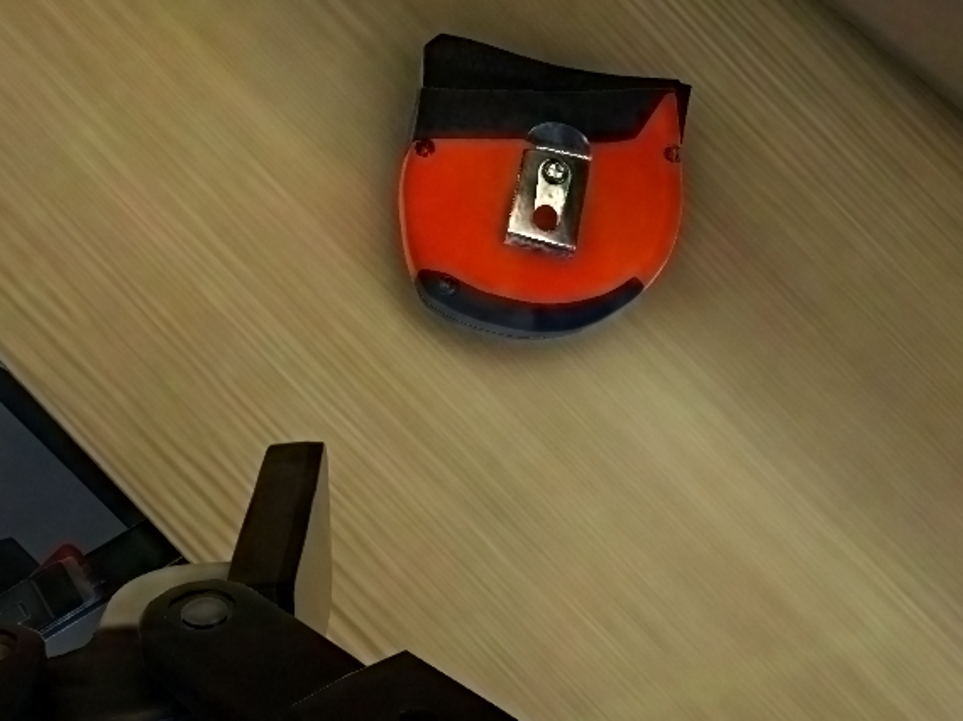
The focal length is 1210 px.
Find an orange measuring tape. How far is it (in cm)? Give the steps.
Location: (579, 217)
Endpoints: (401, 172), (678, 225)
Apparent size = sqrt((678 - 401)^2 + (225 - 172)^2) = 282 px
Real size ≈ 7.8 cm
Depth = focal length * real size / apparent size = 1210 * 7.8 / 282 = 33.5 cm
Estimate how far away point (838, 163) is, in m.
0.38
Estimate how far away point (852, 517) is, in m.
0.37
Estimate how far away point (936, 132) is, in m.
0.39
